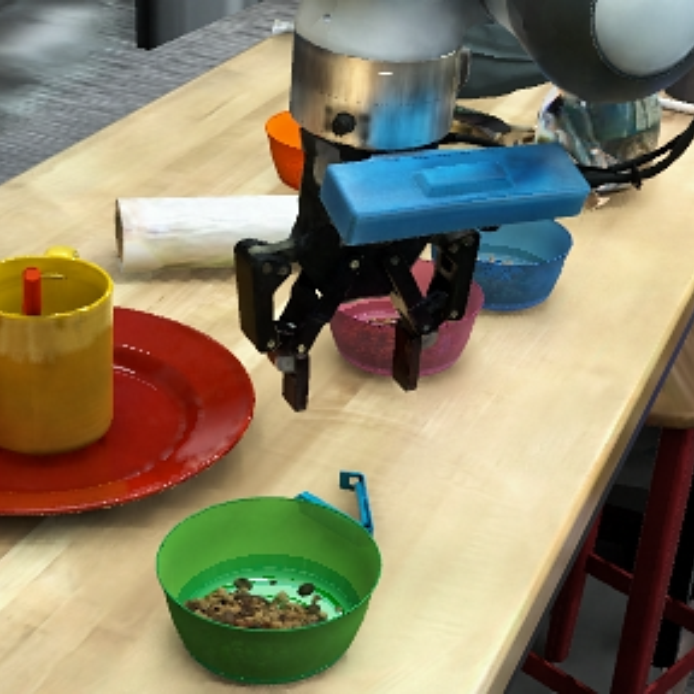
A gripper closing on the green bowl located at (186, 569) needs an opening of about 113 mm.
A straight line from the green bowl located at (186, 569) to the yellow mug located at (27, 357) would be 174 mm long.
